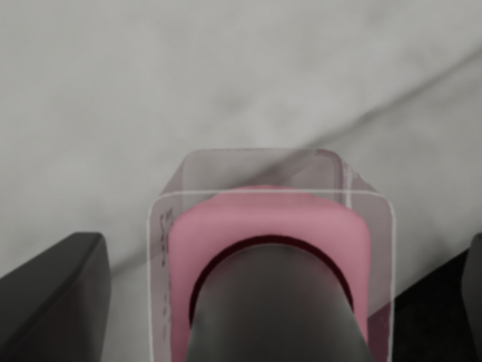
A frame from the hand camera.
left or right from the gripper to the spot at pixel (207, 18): left
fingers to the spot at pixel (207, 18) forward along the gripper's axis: 3.6 cm
